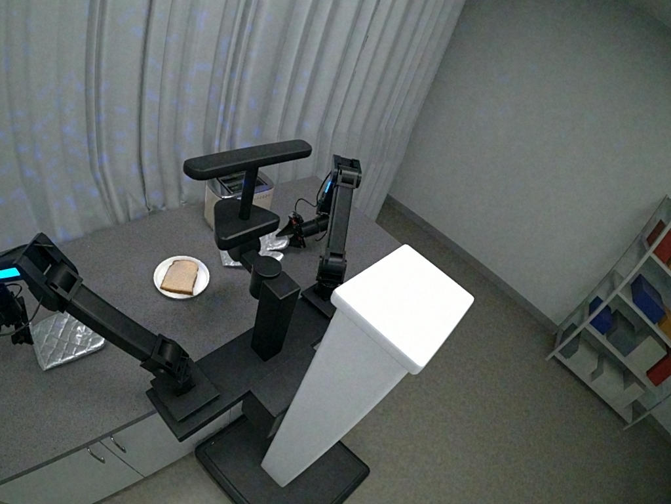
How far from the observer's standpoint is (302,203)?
60.70 inches

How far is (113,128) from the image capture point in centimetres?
86.5

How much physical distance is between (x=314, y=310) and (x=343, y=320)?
54.0cm

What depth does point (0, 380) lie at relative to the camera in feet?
1.692

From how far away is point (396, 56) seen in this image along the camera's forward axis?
5.312 feet

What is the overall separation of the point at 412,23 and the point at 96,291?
6.349 feet

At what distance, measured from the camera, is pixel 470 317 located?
8.225ft

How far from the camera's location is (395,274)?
47.3 cm

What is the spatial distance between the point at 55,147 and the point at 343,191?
3.058ft

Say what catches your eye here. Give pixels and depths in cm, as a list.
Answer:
- bread slice (179,270): 100.8 cm
- white plate (204,277): 104.2 cm

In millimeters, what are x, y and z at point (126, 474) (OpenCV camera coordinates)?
(-783, 832, 859)

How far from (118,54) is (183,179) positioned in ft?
1.893

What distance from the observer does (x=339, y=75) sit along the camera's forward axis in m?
1.481

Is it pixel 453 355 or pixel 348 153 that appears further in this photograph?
pixel 453 355

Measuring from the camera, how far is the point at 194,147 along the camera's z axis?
114.3cm

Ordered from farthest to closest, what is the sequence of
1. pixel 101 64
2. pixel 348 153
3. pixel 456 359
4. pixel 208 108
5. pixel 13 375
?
pixel 456 359 → pixel 348 153 → pixel 208 108 → pixel 101 64 → pixel 13 375

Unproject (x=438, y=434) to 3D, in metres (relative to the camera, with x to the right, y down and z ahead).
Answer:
(0.603, 1.063, 1.663)

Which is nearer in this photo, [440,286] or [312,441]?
[440,286]
